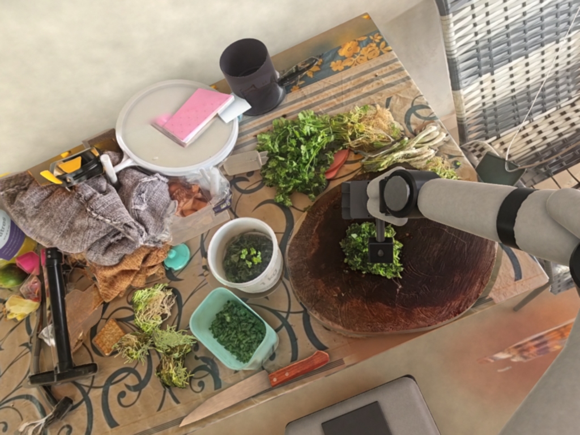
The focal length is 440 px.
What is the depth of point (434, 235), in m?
0.89
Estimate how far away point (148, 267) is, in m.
1.02
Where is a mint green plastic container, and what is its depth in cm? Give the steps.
Position in the image: (205, 315)
Edges: (201, 302), (265, 361)
Size in pixels = √((265 − 201)² + (361 − 302)²) = 87 px
Physical size ≈ 17.6 cm
Depth = focal length × physical size / size in pixels = 440 × 17.6 / 87 = 89.0 cm
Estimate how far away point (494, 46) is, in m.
1.29
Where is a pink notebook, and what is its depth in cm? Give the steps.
Position in the image: (199, 117)
Edges: (168, 134), (233, 92)
Size in pixels = √((233 − 168)² + (134 − 92)²) = 77 px
Physical size ≈ 20.6 cm
Depth = focal length × physical size / size in pixels = 440 × 20.6 / 77 = 117.7 cm
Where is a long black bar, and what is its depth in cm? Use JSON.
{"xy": [54, 297], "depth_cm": 99.8}
